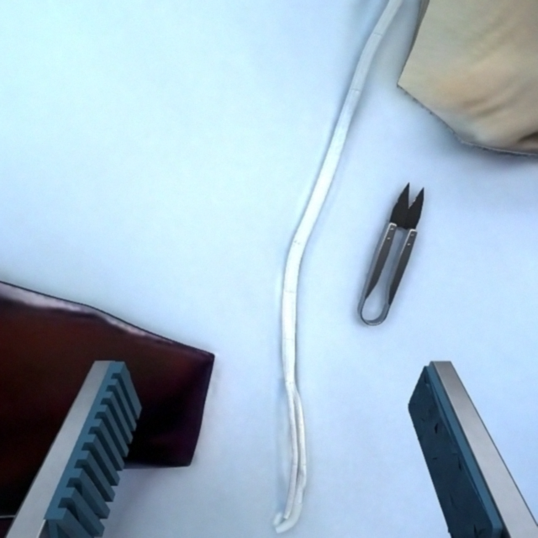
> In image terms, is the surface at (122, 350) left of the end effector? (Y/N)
Y
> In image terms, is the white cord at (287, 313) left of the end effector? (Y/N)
N
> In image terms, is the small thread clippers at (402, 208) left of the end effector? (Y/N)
N
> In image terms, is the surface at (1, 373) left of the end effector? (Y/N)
Y
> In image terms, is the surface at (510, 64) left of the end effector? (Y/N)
N
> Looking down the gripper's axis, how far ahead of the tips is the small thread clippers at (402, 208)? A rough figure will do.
Approximately 16 cm
